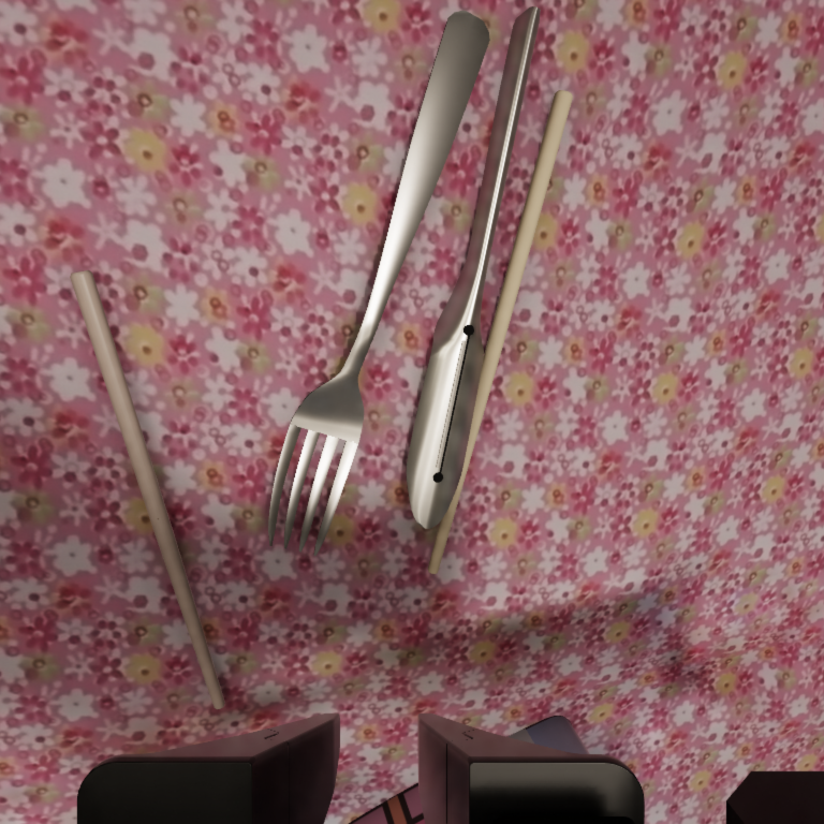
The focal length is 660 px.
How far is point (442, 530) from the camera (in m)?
0.266
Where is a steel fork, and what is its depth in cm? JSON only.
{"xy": [452, 77], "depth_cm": 22.2}
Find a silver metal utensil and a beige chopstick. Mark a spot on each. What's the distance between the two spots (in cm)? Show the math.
Silver metal utensil: at (455, 342), depth ~ 24.2 cm
Beige chopstick: at (175, 562), depth ~ 23.8 cm
Difference across the image ~ 12.9 cm
Depth difference = 24.2 - 23.8 = 0.4 cm
Distance = sqrt(difference across the image**2 + depth difference**2) = sqrt(12.9**2 + 0.4**2) = 12.9 cm
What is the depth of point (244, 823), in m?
0.108
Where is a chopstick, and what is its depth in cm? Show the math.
Position in the image: (560, 111)
Edge pixels: (429, 572), (564, 91)
Span in pixels = sqrt((564 - 429)**2 + (572 - 91)**2) = 500 px
Actual span ~ 18.9 cm
Distance from the camera = focal length * actual span / span in pixels = 660 * 18.9 / 500 = 24.9 cm
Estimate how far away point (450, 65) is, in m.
0.222
